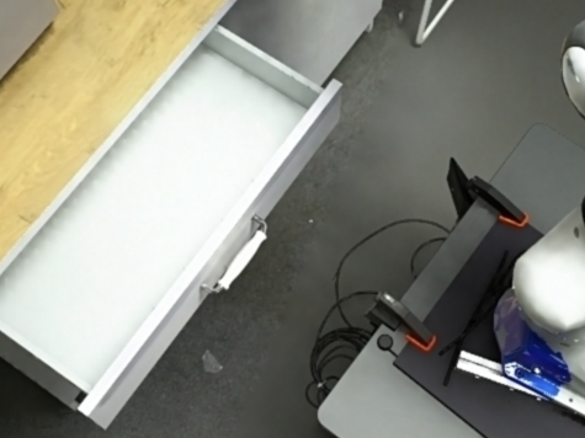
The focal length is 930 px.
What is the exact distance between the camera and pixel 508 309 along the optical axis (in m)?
1.296

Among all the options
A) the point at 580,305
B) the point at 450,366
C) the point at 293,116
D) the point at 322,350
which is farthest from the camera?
the point at 322,350

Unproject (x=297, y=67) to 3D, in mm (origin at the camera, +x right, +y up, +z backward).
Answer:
(11, 332, -2029)

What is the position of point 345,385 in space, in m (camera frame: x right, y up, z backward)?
(0.076, -0.239, -1.349)

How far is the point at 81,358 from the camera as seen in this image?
4.538ft

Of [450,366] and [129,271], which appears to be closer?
[450,366]

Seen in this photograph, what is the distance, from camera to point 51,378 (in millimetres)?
1811

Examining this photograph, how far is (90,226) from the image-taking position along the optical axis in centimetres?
145.5

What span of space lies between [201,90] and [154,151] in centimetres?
13.2

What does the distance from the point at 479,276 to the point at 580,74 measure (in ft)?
2.291

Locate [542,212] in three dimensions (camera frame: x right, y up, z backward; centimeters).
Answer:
(39.1, 1.0, -144.4)

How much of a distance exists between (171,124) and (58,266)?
286 mm

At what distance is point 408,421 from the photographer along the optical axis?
133.0 cm

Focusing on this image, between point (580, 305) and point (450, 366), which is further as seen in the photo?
point (450, 366)

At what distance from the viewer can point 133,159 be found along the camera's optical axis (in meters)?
1.495

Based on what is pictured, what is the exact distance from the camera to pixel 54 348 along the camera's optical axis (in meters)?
1.389

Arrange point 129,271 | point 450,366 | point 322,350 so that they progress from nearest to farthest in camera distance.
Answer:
1. point 450,366
2. point 129,271
3. point 322,350

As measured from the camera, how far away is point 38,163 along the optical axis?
134.6cm

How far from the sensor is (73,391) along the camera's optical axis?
6.487 ft

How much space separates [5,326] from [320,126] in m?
0.546

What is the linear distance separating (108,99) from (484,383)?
0.684 meters

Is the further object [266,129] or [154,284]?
[266,129]

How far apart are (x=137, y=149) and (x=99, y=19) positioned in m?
0.212
